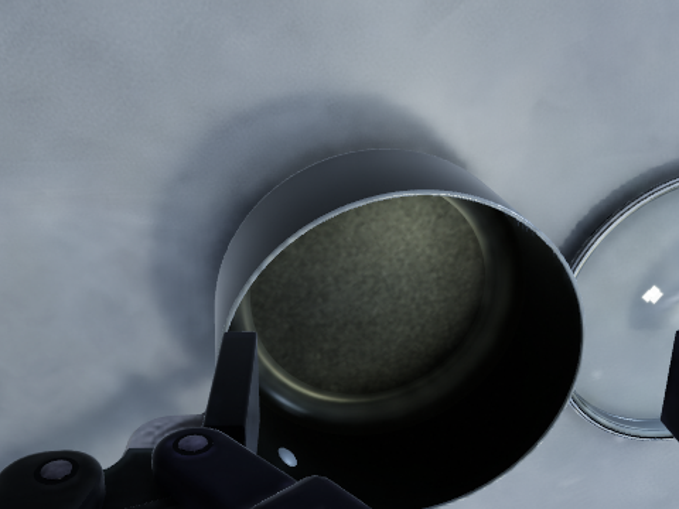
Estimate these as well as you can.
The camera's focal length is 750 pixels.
Comparing the spot at (270,79) and the spot at (180,381), the more distant object is the spot at (180,381).
distance from the spot at (94,65) to the spot at (180,381) is roughly 0.17 meters
The photo places the spot at (94,65) at a depth of 0.33 meters.
Between the spot at (467,301) and the spot at (51,369), the distance is 0.22 meters.
The camera depth at the spot at (190,157) is 0.35 meters.
Judging by eye, the spot at (467,301) is 0.40 meters from the camera.
The camera sees the spot at (51,369) at a depth of 0.38 meters.
